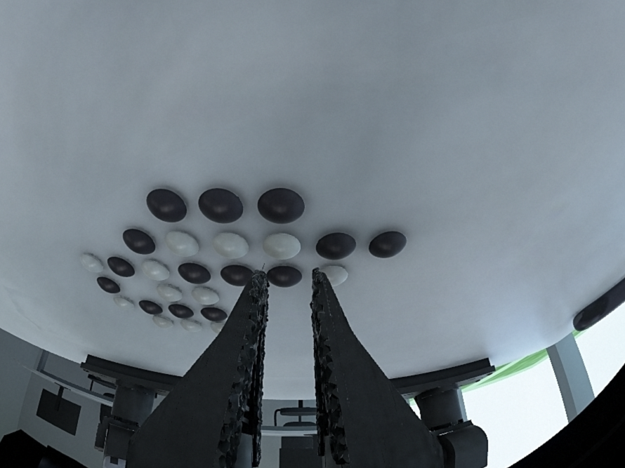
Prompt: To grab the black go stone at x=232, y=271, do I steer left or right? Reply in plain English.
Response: For the black go stone at x=232, y=271, it's left.

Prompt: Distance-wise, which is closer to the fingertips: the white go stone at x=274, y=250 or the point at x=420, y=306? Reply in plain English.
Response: Closest is the white go stone at x=274, y=250.

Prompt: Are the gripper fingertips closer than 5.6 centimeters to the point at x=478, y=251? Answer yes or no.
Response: No.

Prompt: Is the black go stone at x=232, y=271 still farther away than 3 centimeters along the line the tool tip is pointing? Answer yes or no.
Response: No.

